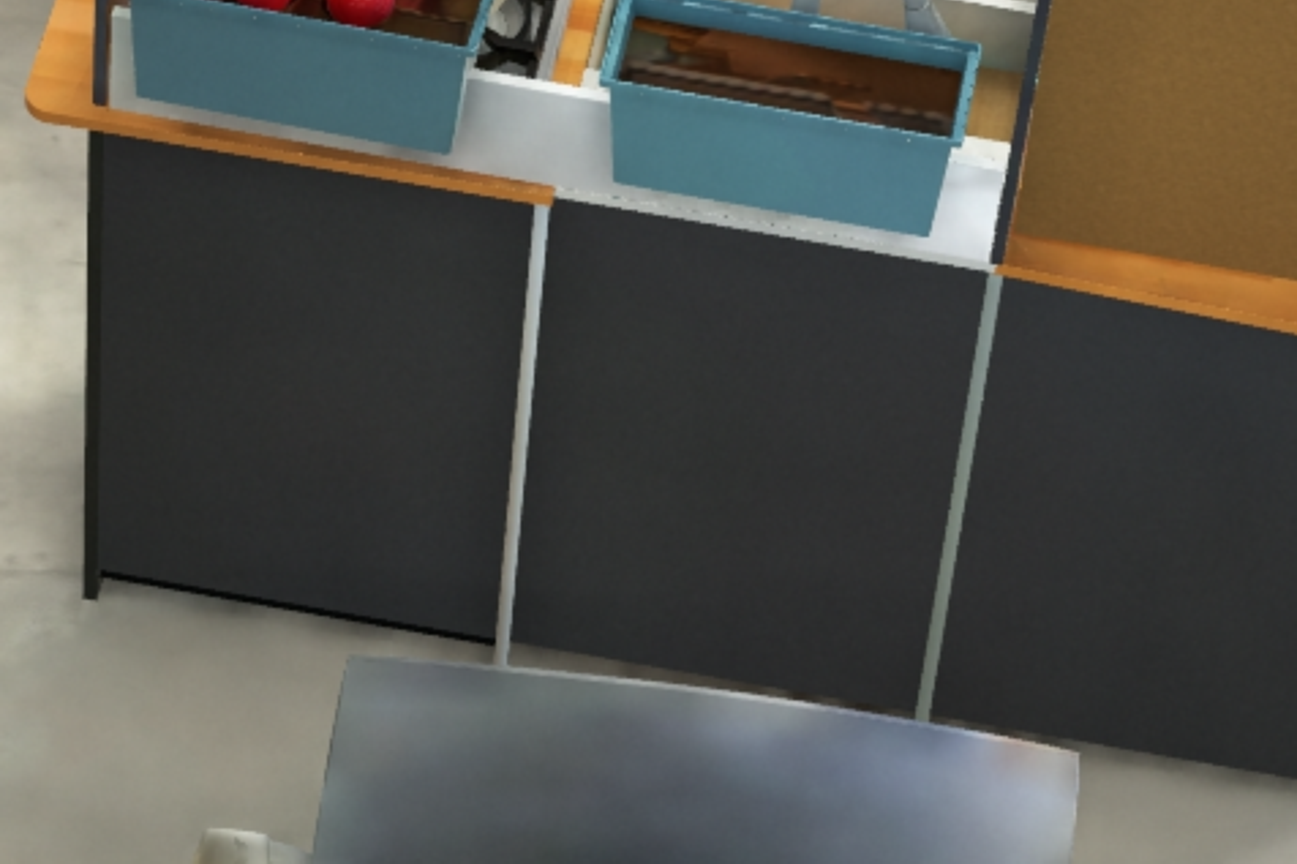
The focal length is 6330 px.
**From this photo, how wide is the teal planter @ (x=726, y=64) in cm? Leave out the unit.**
14

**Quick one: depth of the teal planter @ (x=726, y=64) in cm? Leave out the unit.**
451

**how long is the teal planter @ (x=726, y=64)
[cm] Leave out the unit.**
26

